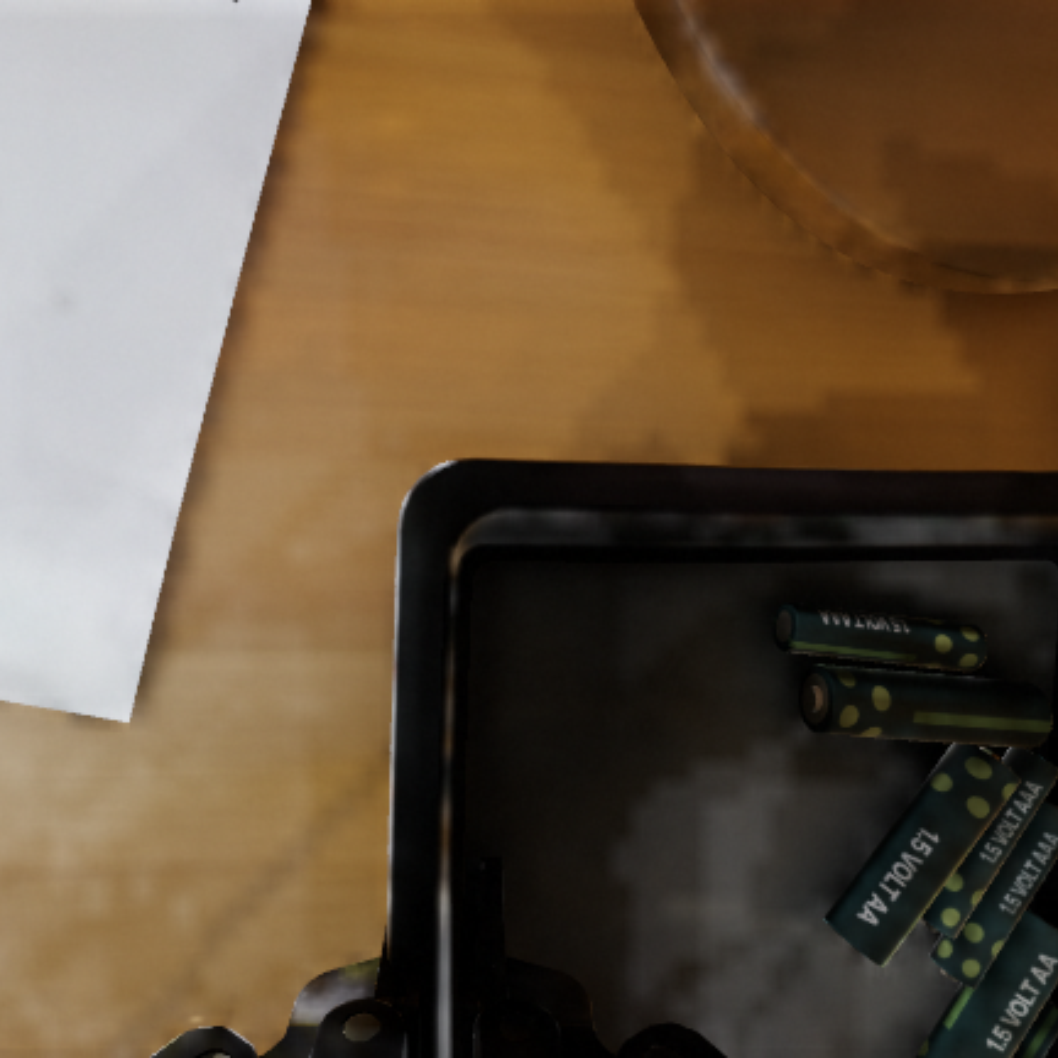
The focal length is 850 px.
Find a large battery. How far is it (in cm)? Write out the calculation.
Location: (929, 718)
Edge pixels: (798, 697), (1052, 715)
Size in pixels = √((1052 - 798)² + (715 - 697)²) = 255 px
Actual size ≈ 5.2 cm
Depth = focal length × actual size / size in pixels = 850 × 5.2 / 255 = 17.3 cm
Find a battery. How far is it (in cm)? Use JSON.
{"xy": [980, 1020], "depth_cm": 18.3}
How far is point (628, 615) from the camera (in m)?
0.177
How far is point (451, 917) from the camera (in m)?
0.176
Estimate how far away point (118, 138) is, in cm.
18.0
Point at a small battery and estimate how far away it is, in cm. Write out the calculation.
Location: (946, 645)
Edge pixels: (774, 625), (986, 649)
Size in pixels = √((986 - 774)² + (649 - 625)²) = 213 px
Actual size ≈ 4.4 cm
Depth = focal length × actual size / size in pixels = 850 × 4.4 / 213 = 17.6 cm
